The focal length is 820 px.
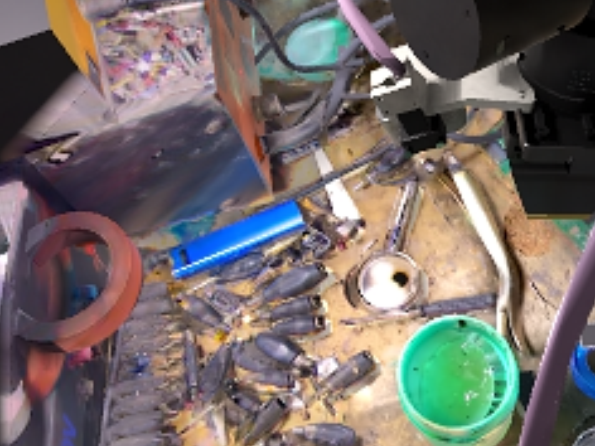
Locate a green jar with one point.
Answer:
[462, 389]

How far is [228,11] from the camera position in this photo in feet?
1.805

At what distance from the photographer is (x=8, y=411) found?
43.3 centimetres

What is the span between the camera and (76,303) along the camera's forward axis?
0.521 metres

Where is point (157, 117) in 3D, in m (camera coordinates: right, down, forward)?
(-0.078, -0.061, 0.478)

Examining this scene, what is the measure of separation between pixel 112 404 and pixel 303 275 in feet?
0.448

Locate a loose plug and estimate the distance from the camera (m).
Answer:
(223, 366), 0.520 m

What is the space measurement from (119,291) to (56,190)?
0.340 ft

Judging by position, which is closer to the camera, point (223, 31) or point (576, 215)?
point (576, 215)

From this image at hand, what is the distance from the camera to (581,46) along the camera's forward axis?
340 millimetres

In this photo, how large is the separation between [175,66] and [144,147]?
0.058 m

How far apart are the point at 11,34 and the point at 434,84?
19.7 centimetres

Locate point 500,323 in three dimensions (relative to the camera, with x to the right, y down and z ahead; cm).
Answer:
(12.3, 6.1, 49.1)

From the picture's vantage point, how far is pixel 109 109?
445mm

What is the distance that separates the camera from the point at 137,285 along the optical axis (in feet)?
1.502

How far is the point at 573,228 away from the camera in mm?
513

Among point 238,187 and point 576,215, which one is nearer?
point 576,215

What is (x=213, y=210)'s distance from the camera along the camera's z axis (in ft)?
1.880

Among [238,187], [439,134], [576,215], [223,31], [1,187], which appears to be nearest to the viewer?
[439,134]
